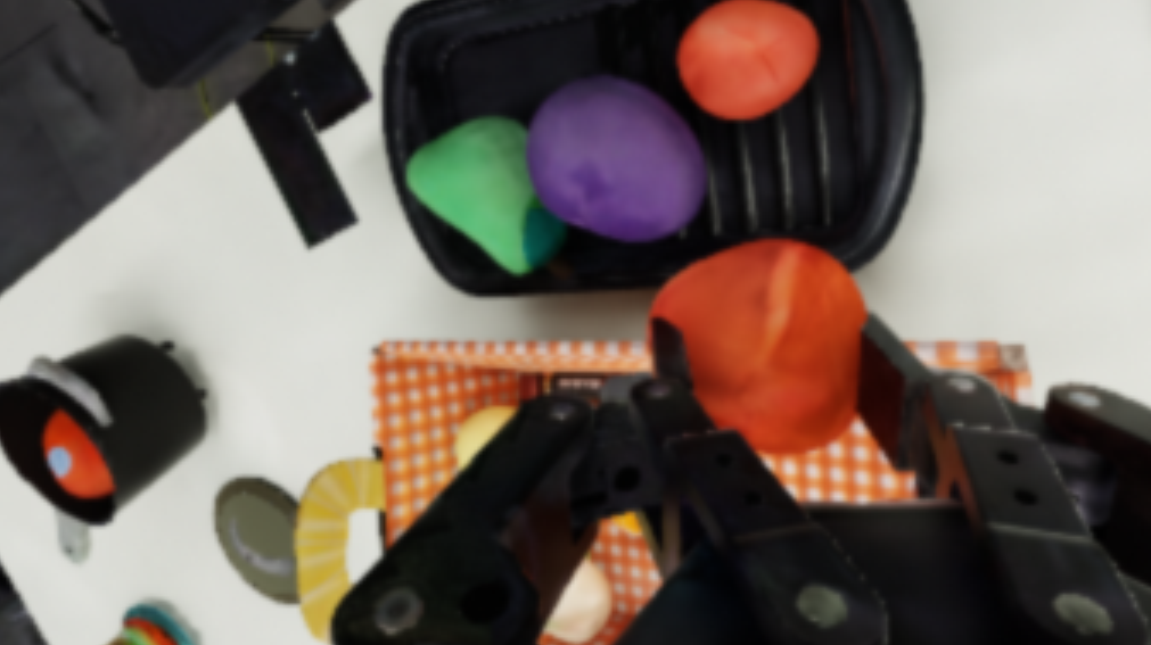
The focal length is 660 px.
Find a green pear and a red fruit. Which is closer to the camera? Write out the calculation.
Green pear: pixel (503, 196), depth: about 30.3 cm
Red fruit: pixel (780, 356), depth: about 13.8 cm
Depths: 13.8 < 30.3
Answer: red fruit
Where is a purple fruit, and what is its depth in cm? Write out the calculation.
Location: (623, 138)
Edges: (529, 125), (706, 191)
Size in pixels = sqrt((706 - 529)^2 + (191 - 125)^2) = 189 px
True size: about 8.1 cm
Distance = focal length * true size / size in pixels = 660 * 8.1 / 189 = 28.3 cm
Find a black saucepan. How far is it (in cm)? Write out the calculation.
Location: (141, 383)
Edges: (27, 481), (187, 374)
Size in pixels = sqrt((187 - 27)^2 + (481 - 374)^2) = 192 px
True size: about 13.5 cm
Distance = focal length * true size / size in pixels = 660 * 13.5 / 192 = 46.4 cm
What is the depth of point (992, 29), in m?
0.264
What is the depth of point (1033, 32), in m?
0.259
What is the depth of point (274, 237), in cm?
43.6
